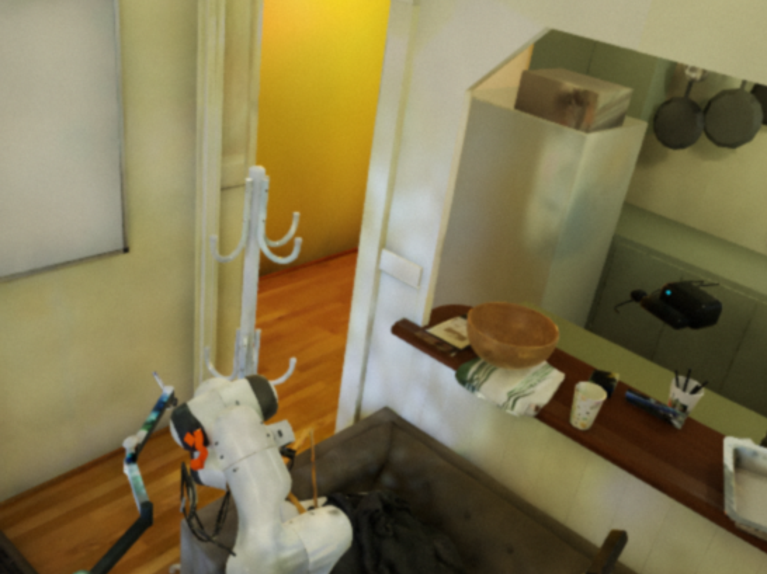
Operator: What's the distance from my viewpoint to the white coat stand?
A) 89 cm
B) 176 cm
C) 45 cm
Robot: B)
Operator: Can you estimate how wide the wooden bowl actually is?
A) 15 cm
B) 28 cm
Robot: B)
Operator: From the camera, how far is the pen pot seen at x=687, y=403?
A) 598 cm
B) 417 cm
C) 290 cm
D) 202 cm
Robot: D)
